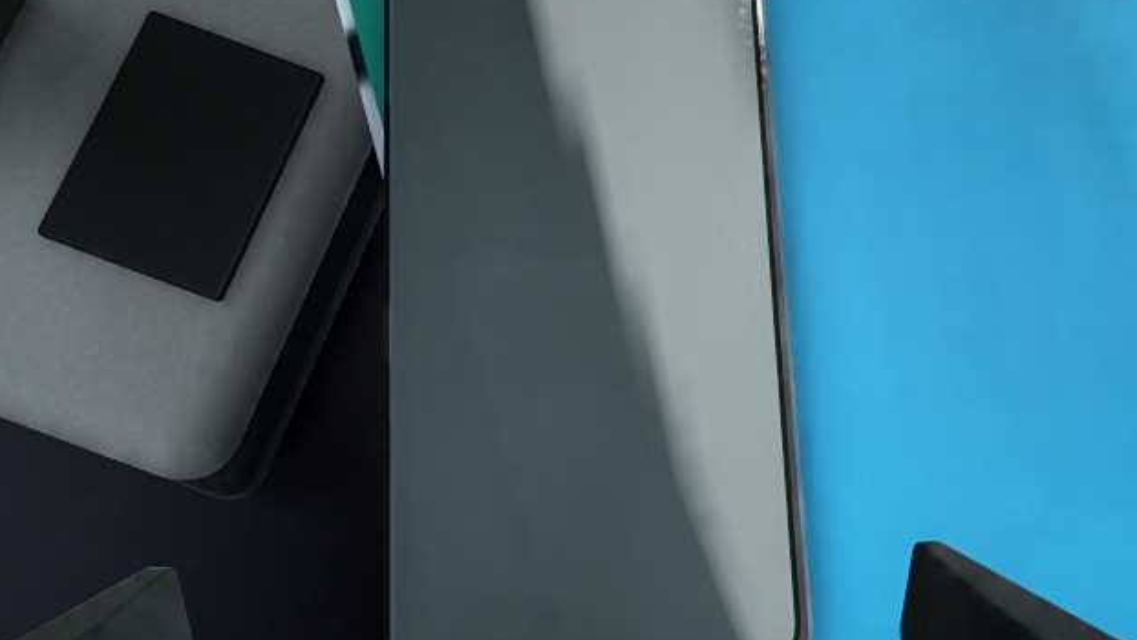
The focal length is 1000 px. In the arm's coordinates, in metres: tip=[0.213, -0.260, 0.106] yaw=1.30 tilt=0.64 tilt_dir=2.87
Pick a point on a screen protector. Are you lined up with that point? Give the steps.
Screen protector: at (521, 414)
Spot straight below the gripper: (559, 568)
Error right in the image ≈ -0.007 m
Error up in the image ≈ 0.027 m
Image right, in the arm's axes = (cos(yaw), sin(yaw)) = (cos(1.30), sin(1.30)) = (0.267, 0.964)
Image up, in the arm's axes = (-sin(yaw), cos(yaw)) = (-0.964, 0.267)
Move = error right × image right + error up × image up = -0.007 × (0.267, 0.964) + 0.027 × (-0.964, 0.267) = (-0.028, 0.000) m
Target = tip + move = (0.213, -0.260) + (-0.028, 0.000) = (0.185, -0.260) m
Distance to move = √((-0.028)² + 0.000²) = 0.028 m
Lined up (within 0.02 m)? 0.028 ≥ 0.02, so no
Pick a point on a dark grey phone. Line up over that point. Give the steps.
Dark grey phone: at (779, 240)
Spot straight below the gripper: (559, 568)
Error right in the image ≈ 0.042 m
Error up in the image ≈ 0.059 m
Image right, in the arm's axes = (cos(yaw), sin(yaw)) = (cos(1.30), sin(1.30)) = (0.267, 0.964)
Image up, in the arm's axes = (-sin(yaw), cos(yaw)) = (-0.964, 0.267)
Move = error right × image right + error up × image up = 0.042 × (0.267, 0.964) + 0.059 × (-0.964, 0.267) = (-0.046, 0.056) m
Target = tip + move = (0.213, -0.260) + (-0.046, 0.056) = (0.167, -0.204) m
Distance to move = √((-0.046)² + 0.056²) = 0.072 m
Already lined up (within 0.02 m)? 0.072 ≥ 0.02, so no
